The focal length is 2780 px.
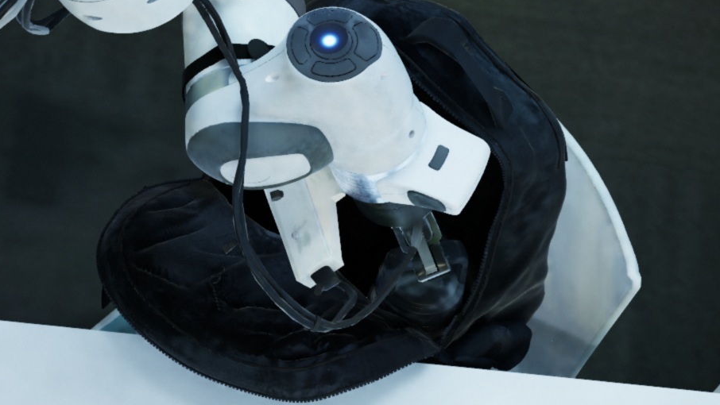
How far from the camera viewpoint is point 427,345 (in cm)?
236.9

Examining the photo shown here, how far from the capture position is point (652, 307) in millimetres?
3326

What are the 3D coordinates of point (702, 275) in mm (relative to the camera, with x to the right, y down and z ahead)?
(415, 88, 3364)

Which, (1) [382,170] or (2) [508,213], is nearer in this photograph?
(1) [382,170]

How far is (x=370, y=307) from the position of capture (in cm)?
216.3

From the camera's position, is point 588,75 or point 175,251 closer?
point 175,251

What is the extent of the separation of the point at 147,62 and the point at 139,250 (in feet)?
3.572

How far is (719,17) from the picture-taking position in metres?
3.609

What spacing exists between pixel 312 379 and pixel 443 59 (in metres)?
0.296

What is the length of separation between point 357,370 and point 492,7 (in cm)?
133.8

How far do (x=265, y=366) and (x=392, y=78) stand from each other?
30.4cm

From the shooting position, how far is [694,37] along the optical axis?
11.754 ft

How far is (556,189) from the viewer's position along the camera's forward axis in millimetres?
2385

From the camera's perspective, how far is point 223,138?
2.125m

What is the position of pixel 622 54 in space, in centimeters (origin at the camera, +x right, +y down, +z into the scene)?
(33.6, -19.0, 355.0)

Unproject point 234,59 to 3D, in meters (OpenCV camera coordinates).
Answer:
(-0.097, -0.109, 2.133)

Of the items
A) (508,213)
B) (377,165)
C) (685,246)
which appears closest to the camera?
(377,165)

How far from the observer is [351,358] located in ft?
7.540

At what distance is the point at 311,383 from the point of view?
7.503 ft

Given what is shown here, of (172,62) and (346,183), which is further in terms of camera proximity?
(172,62)

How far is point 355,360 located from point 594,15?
1.370m

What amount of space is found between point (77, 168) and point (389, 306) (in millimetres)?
1009

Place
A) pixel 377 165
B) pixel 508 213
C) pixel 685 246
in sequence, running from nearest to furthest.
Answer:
pixel 377 165, pixel 508 213, pixel 685 246
